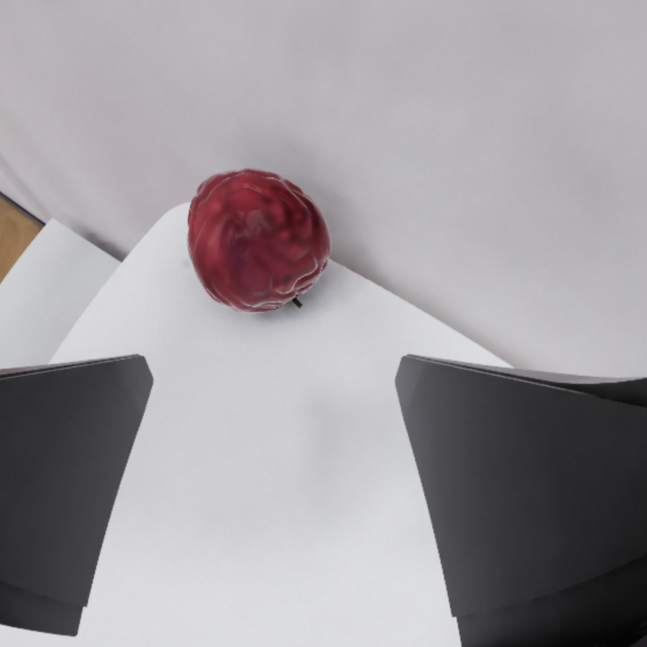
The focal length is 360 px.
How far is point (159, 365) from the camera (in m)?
0.183
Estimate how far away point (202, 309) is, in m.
0.194
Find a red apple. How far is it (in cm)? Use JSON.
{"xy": [254, 239], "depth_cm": 13.9}
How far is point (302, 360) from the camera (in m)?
0.184
